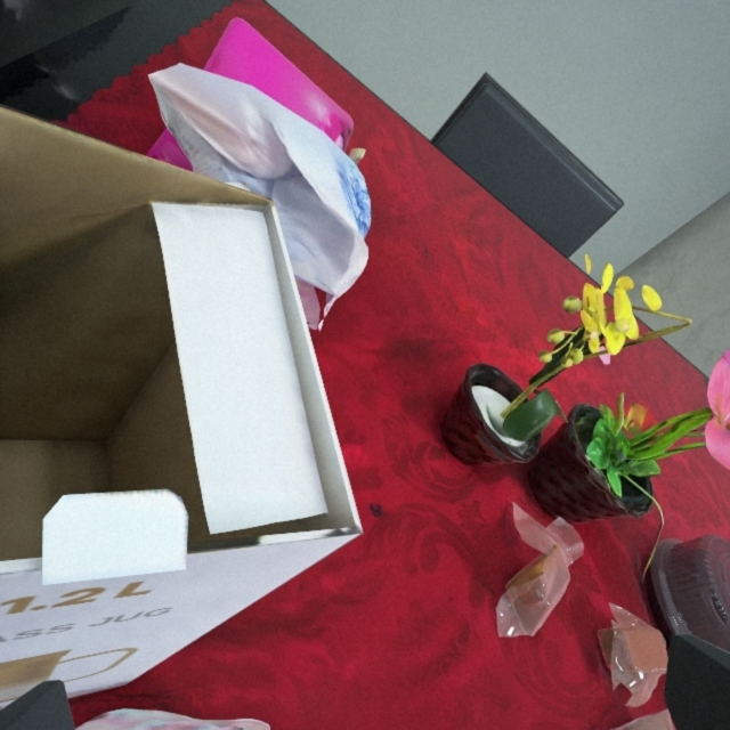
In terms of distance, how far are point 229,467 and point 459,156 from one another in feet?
3.867

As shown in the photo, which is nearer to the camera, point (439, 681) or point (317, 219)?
point (317, 219)

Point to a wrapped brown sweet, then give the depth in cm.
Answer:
(538, 598), 54.3 cm

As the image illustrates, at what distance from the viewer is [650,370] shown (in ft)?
4.084

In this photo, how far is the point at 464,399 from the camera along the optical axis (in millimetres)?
626

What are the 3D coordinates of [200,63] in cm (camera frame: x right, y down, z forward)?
(-22.6, -41.4, 79.8)

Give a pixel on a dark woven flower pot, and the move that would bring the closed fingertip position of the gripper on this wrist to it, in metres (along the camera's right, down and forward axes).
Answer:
(583, 464), offset (0.240, 0.056, 0.544)

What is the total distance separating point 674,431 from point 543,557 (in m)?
0.203

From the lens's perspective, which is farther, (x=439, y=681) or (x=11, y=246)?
(x=439, y=681)

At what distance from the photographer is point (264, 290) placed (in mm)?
258

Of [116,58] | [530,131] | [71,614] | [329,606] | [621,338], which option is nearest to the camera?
[71,614]

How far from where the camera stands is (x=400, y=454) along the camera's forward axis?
60.7cm

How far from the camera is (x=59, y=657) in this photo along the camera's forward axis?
9.05 inches

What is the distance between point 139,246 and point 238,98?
27.7cm

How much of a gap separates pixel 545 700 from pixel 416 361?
0.380 m

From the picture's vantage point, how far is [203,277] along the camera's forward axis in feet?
0.809

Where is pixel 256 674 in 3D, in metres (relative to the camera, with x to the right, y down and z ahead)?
(-0.074, 0.211, 0.396)

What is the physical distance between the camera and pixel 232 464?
20.4cm

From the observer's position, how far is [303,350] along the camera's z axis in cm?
24.1
